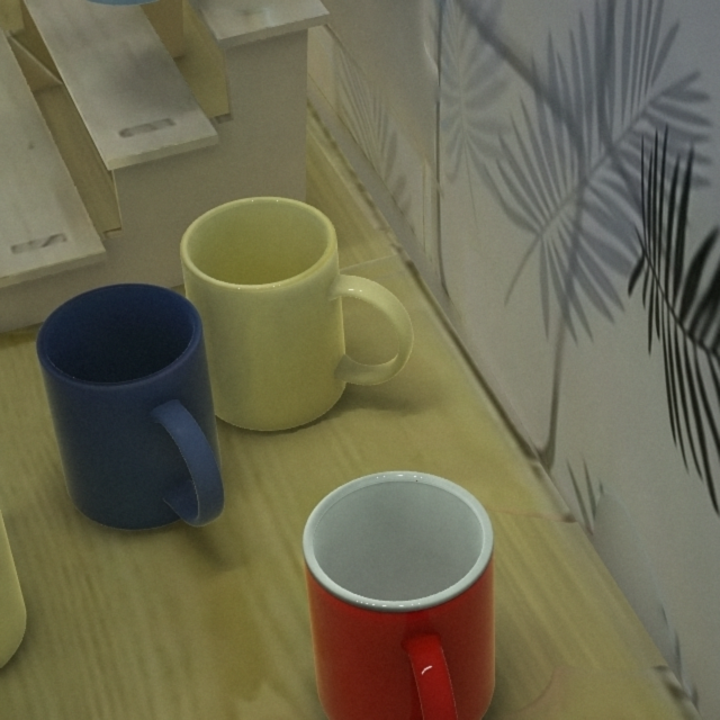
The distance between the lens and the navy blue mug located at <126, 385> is 83 centimetres.
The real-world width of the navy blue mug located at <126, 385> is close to 8 centimetres.
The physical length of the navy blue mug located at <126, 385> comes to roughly 12 centimetres.
